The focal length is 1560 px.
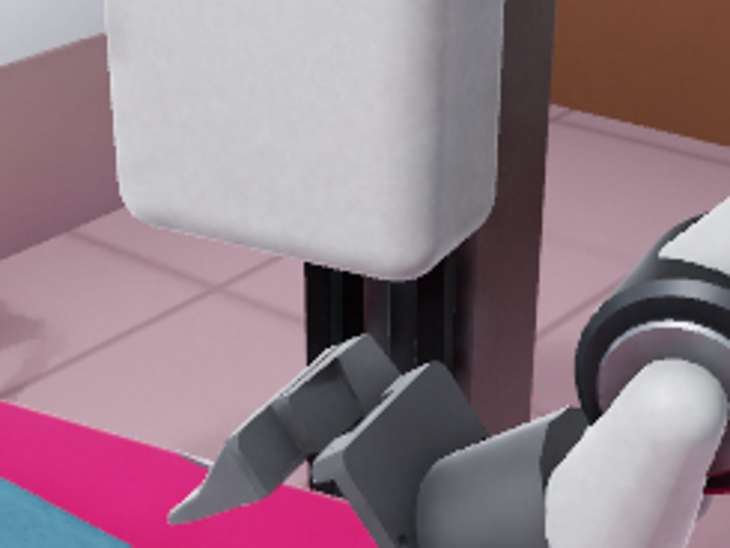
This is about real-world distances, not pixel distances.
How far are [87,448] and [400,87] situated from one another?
0.215 m

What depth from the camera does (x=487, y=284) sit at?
838mm

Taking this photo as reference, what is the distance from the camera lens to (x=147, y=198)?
0.728 meters

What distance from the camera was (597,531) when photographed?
0.394 m

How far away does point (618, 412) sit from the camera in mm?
375

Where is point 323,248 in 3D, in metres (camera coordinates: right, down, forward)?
(-0.019, -0.011, 0.691)

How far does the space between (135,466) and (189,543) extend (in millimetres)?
66

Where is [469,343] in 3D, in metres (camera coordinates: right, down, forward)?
(0.055, 0.038, 0.837)

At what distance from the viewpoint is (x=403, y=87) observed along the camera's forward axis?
25.32 inches

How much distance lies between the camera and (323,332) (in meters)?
0.859

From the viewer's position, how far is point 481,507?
42.7 cm

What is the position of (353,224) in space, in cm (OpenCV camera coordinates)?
(-0.5, -2.1, 67.8)

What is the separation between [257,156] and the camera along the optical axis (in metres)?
0.688

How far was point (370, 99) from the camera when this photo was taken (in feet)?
2.130
